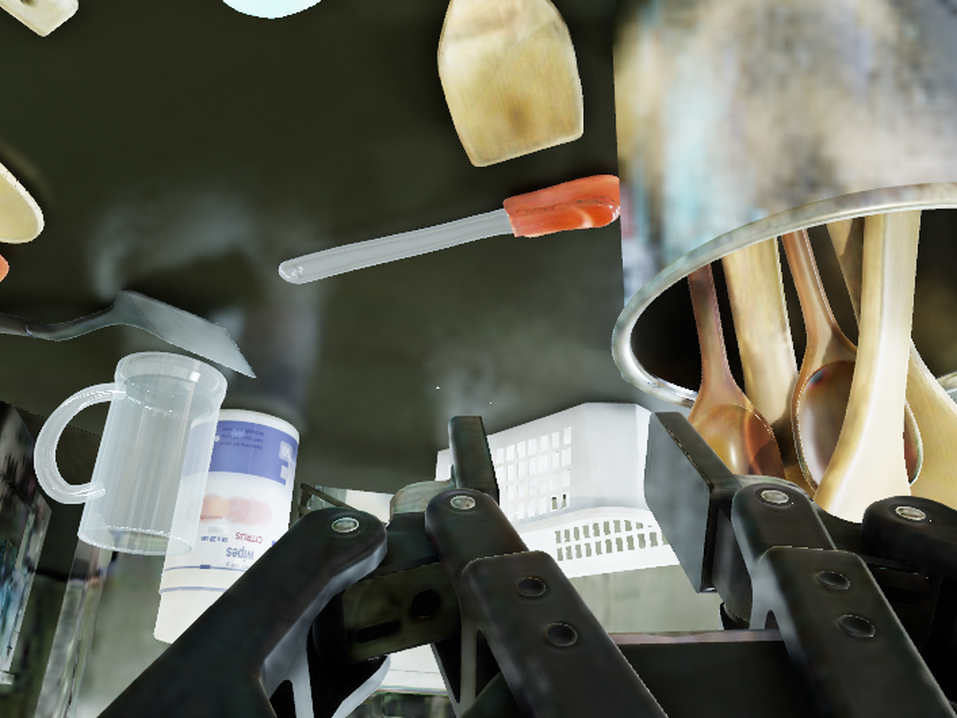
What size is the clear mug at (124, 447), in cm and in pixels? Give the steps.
True span ≈ 16.8 cm
Edges: (104, 548), (144, 352)
Apparent span = √((144 − 104)² + (548 − 352)²) = 200 px
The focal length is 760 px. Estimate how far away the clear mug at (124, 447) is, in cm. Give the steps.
Depth = focal length × true span ÷ apparent span = 760 × 16.8 ÷ 200 = 63.8 cm
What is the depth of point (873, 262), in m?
0.259
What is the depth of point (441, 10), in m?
0.326
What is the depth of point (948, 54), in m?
0.213
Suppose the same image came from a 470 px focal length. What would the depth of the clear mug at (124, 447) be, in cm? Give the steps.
Depth = focal length × true span ÷ apparent span = 470 × 16.8 ÷ 200 = 39.5 cm
